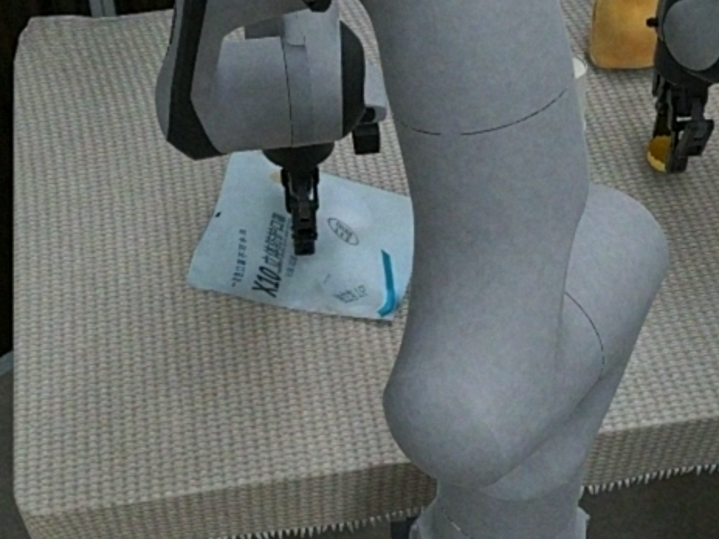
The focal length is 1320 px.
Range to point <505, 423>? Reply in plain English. I'd say 81.3 centimetres.
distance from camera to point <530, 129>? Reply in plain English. I'd estimate 75.2 centimetres.
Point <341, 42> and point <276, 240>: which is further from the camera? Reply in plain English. point <276, 240>
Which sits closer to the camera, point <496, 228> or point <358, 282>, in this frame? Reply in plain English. The closer one is point <496, 228>.
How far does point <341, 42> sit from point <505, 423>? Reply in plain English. Roughly 44.8 centimetres in a straight line.
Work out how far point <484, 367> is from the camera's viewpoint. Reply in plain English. 80.9 centimetres from the camera.
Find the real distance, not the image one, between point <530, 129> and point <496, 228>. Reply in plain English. About 6.5 centimetres apart.
